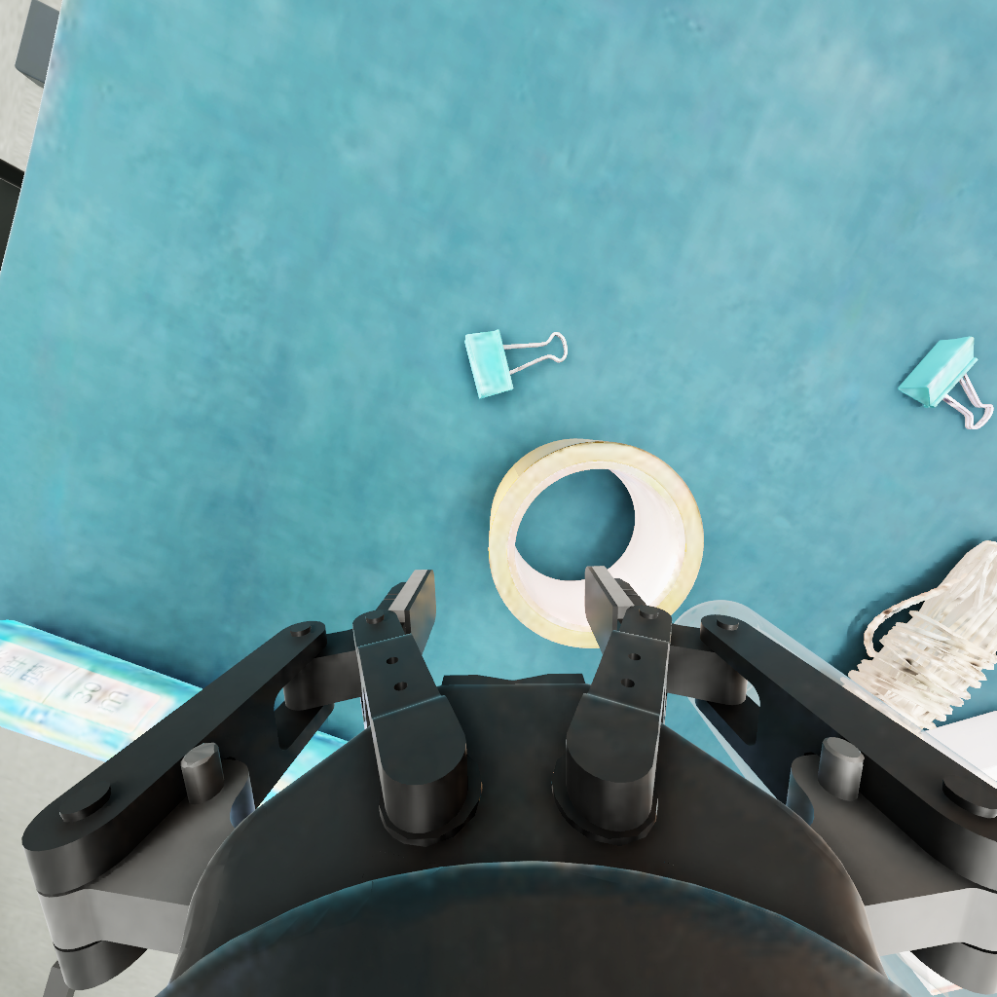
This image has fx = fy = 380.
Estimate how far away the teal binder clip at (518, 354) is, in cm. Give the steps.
Physical size ≈ 5.6 cm
Edge pixels: (471, 367), (566, 342)
Size in the image = √((566 − 471)² + (367 − 342)²) = 98 px
Depth = focal length × physical size ÷ size in the image = 380 × 5.6 ÷ 98 = 21.7 cm
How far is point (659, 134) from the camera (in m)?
0.194
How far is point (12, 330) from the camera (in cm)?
20.9
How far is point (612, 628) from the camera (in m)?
0.114
